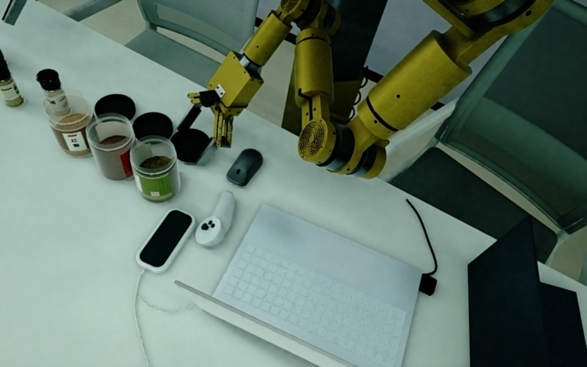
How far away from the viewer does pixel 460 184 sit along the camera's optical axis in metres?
1.23

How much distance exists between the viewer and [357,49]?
41.63 inches

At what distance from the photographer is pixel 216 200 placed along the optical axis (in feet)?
2.85

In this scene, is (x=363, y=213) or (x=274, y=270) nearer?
(x=274, y=270)

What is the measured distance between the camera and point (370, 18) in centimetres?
98.8

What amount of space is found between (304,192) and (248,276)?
0.23m

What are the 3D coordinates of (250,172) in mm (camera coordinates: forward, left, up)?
(891, 92, 22)

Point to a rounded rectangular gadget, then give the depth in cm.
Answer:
[160,261], 76.0 cm

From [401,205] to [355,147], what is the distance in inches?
11.98

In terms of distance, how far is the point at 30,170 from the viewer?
0.84 m

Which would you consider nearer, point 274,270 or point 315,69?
point 315,69

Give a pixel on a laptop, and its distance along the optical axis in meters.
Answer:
(345, 321), 0.747 meters

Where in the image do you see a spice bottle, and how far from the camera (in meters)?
(9, 86), 0.874 meters

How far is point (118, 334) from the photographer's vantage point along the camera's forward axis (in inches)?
27.42

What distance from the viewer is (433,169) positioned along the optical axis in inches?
49.20

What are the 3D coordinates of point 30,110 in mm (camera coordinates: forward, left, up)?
(924, 579, 159)

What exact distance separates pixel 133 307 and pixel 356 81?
0.78 m

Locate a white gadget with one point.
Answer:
[216, 231]

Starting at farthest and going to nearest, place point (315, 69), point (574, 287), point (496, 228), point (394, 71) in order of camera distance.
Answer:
point (496, 228) > point (574, 287) > point (315, 69) > point (394, 71)

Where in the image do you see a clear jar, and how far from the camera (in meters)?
[69, 119], 0.785 meters

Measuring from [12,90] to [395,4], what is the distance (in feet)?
5.38

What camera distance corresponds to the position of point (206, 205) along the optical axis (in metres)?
0.86
